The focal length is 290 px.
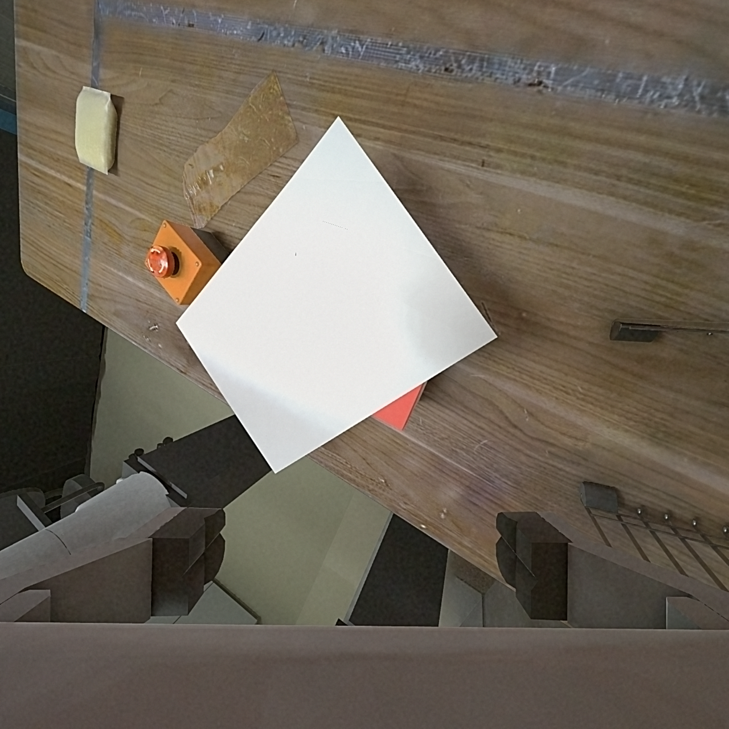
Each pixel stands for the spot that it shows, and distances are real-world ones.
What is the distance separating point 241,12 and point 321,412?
464 mm

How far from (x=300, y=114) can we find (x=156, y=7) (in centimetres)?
26.5

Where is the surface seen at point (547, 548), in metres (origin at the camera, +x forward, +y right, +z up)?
(0.066, 0.042, -0.042)

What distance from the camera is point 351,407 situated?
10.96 inches

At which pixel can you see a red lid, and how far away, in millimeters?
(394, 412), 264 millimeters

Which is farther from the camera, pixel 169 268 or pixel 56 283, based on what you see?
pixel 56 283

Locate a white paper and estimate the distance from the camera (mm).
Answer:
(339, 382), 278 mm

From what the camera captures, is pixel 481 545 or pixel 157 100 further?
pixel 157 100

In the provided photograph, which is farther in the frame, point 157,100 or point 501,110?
point 157,100

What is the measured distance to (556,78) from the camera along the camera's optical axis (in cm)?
24.2

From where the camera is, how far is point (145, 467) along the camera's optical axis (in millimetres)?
576

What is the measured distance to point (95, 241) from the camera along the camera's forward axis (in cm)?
50.1

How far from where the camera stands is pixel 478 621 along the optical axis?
1250 mm

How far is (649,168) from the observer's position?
0.759 feet

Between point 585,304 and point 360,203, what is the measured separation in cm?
22.2

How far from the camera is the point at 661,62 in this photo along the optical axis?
0.22m

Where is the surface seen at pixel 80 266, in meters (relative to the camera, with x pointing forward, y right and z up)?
(0.530, -0.525, 0.181)

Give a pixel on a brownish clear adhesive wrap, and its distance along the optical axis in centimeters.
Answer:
(258,143), 35.2 centimeters

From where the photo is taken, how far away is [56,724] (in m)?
0.02

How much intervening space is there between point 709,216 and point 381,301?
263 millimetres

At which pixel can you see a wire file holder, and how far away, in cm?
[598,500], 27.3 cm
